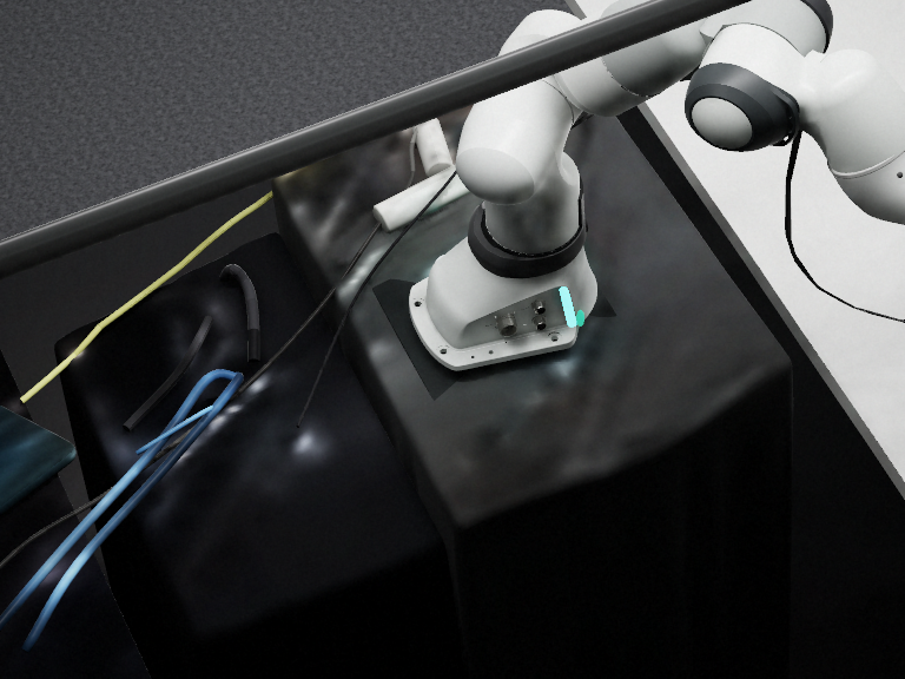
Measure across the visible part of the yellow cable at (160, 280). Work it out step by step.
Actual size ≈ 40.6 cm
Opposite edges: (23, 395), (268, 192)
Apparent size = √((268 − 23)² + (395 − 192)²) = 318 px
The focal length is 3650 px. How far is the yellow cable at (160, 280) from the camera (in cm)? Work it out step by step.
Distance = focal length × actual size ÷ apparent size = 3650 × 40.6 ÷ 318 = 466.0 cm
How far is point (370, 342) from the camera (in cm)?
437.1
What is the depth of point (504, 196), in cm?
403.8
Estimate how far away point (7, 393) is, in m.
4.462
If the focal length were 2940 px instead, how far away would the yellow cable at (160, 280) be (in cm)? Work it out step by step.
Distance = focal length × actual size ÷ apparent size = 2940 × 40.6 ÷ 318 = 375.4 cm
